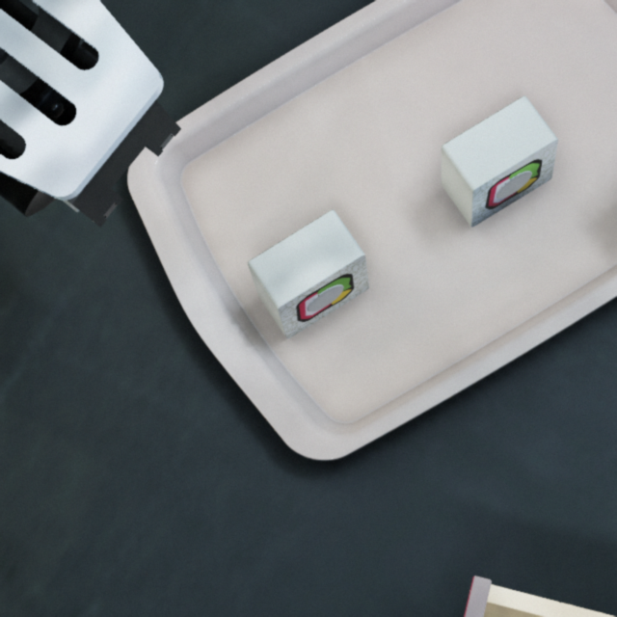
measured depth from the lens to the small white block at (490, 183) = 22.7 in
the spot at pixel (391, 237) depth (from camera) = 24.1 in
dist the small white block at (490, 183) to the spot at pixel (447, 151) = 0.8 in
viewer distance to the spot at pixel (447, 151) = 22.8 in
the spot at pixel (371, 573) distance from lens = 22.6 in
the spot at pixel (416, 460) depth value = 23.0 in
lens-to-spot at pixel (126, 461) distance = 23.4 in
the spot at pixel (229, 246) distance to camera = 24.2 in
